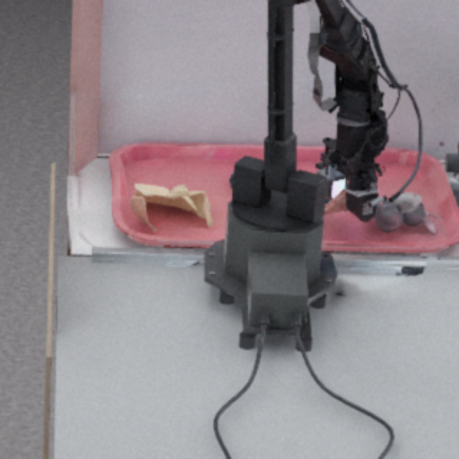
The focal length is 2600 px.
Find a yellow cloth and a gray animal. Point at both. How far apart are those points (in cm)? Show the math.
Yellow cloth: pixel (172, 197), depth ≈ 299.8 cm
Gray animal: pixel (403, 210), depth ≈ 303.4 cm
Difference in the image plane ≈ 27.0 cm
Depth difference = 303.4 − 299.8 = 3.6 cm
Distance = √(difference in the image plane² + depth difference²) = √(27.0² + 3.6²) = 27.2 cm
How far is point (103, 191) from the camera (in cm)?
312.1
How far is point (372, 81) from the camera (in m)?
2.943
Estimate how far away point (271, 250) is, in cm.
280.9
